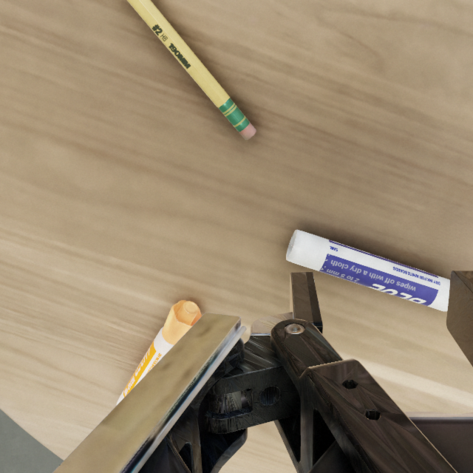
### Looking at this frame, how far are the fingertips from the blue marker near x=426, y=291?
97 millimeters away.

### how far ahead along the gripper direction is the yellow pencil
Close to 68 millimeters.

### my fingertips and the spot at x=343, y=7: how far apart?
I'd put it at 114 millimeters.

### Is the spot at x=90, y=73 positioned less than 300 millimeters from the arm's fingertips?
Yep

### What is the spot at x=14, y=83's position relative to the fingertips, in the tool frame?
It's 157 millimeters to the left, 68 millimeters up and 81 millimeters forward.

